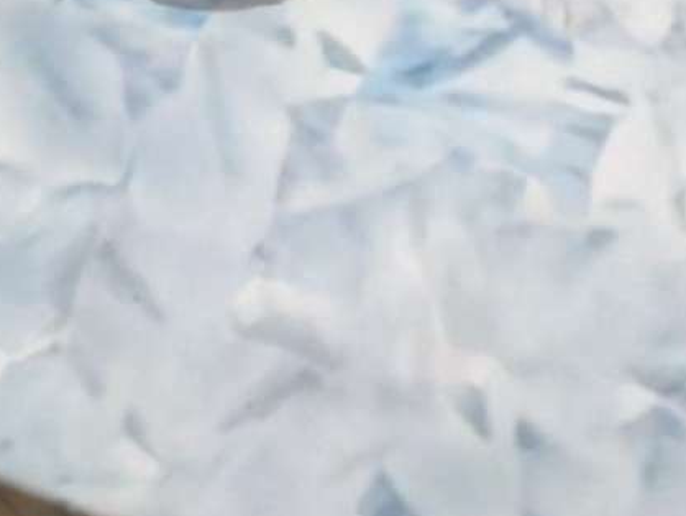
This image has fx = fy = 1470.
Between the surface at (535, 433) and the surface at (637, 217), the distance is 68 millimetres.
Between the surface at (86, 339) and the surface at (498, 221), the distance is 118 millimetres.
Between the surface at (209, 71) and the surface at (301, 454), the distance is 119 millimetres.
